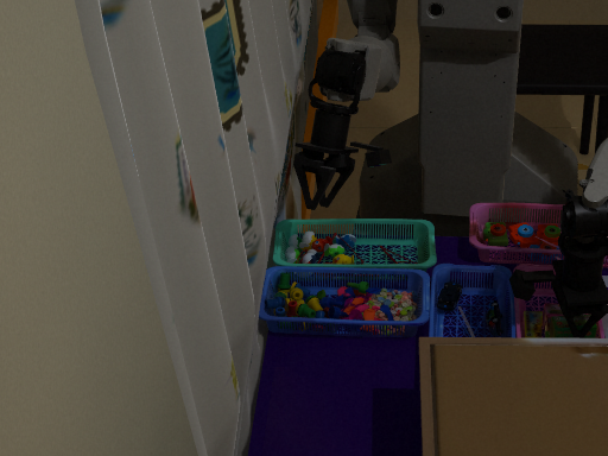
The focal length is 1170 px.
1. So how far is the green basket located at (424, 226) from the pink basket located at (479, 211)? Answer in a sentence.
The distance separating the green basket located at (424, 226) and the pink basket located at (479, 211) is roughly 0.1 m.
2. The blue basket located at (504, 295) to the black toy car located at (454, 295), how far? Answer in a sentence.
Measured point to point, the blue basket located at (504, 295) and the black toy car located at (454, 295) are 0.1 m apart.
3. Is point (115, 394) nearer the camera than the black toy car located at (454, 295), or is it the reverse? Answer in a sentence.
In this photo, of point (115, 394) and the black toy car located at (454, 295), the one closer to the camera is point (115, 394).
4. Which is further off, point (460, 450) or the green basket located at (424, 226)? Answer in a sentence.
In terms of distance to the camera, between point (460, 450) and the green basket located at (424, 226) the larger belongs to the green basket located at (424, 226).
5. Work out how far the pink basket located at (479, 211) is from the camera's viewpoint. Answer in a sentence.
The camera is separated from the pink basket located at (479, 211) by 2.1 m.
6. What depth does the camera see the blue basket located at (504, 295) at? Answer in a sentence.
The distance between the lens and the blue basket located at (504, 295) is 2.0 m.
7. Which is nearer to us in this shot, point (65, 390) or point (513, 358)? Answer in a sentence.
Between point (65, 390) and point (513, 358), the lens is nearest to point (65, 390).
